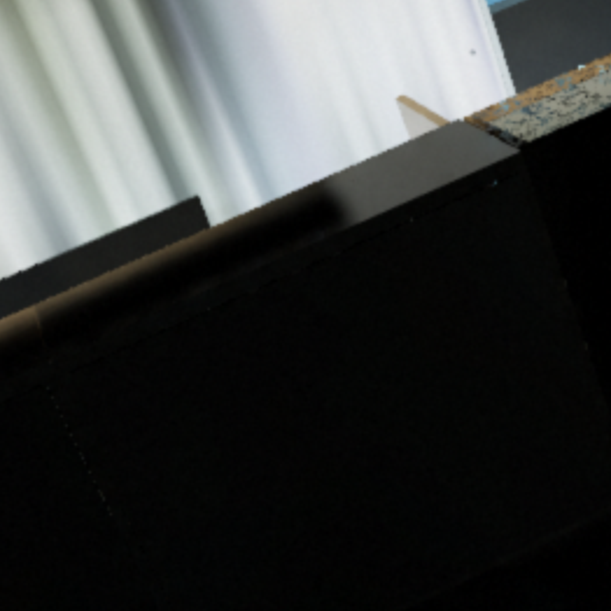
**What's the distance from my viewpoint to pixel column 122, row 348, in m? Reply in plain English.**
From where the picture was taken, pixel column 122, row 348 is about 2.38 meters away.

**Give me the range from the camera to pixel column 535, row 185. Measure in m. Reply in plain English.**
The depth at pixel column 535, row 185 is 2.49 meters.

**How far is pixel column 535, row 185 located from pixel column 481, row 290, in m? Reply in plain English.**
A string stretched from pixel column 535, row 185 to pixel column 481, row 290 would measure 0.18 meters.

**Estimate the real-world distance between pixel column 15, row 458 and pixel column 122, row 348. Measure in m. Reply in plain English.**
The estimated distance from pixel column 122, row 348 to pixel column 15, row 458 is 0.22 meters.

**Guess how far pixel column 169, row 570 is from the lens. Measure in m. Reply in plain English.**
Looking through the camera, pixel column 169, row 570 is about 2.47 meters away.

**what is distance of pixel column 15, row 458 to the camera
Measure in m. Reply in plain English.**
Pixel column 15, row 458 has a depth from the camera of 2.38 meters.

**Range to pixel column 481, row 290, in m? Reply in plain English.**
Seen from the camera, pixel column 481, row 290 lies at a depth of 2.47 meters.

